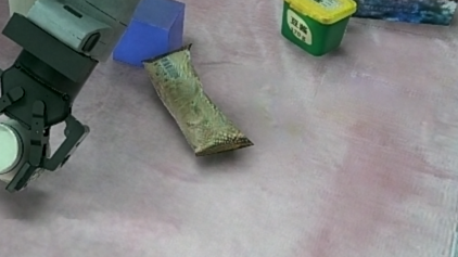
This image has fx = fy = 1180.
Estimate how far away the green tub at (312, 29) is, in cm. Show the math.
Actual size ≈ 8.4 cm
Edges: (282, 23), (342, 37)
Apparent size = √((342 − 282)² + (37 − 23)²) = 62 px
Depth = focal length × actual size ÷ apparent size = 1180 × 8.4 ÷ 62 = 159.9 cm
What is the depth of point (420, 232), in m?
1.358
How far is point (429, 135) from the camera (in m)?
1.502
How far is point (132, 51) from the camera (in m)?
1.520
